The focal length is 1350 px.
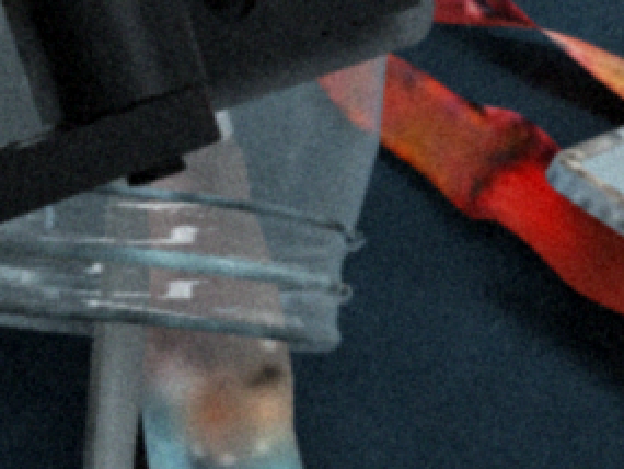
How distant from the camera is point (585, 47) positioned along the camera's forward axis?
0.259 m

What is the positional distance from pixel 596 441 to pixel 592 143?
0.150ft

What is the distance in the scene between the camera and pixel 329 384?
215mm

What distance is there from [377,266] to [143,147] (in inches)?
5.17

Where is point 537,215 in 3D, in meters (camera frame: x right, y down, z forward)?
(0.036, -0.003, 0.224)

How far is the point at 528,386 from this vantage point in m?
0.218

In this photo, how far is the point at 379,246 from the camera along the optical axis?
0.765 feet

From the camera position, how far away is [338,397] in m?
0.213

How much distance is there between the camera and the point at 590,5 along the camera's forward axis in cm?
27.6

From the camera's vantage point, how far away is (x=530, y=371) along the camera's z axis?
21.9cm

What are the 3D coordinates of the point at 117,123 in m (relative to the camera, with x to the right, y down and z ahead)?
(-0.014, -0.008, 0.100)

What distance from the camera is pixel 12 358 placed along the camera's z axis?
21.2 cm

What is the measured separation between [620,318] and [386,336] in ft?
0.128

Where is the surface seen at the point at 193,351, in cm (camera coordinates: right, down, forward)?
(-1.5, 1.5, 17.6)

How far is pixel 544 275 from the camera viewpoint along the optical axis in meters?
0.232
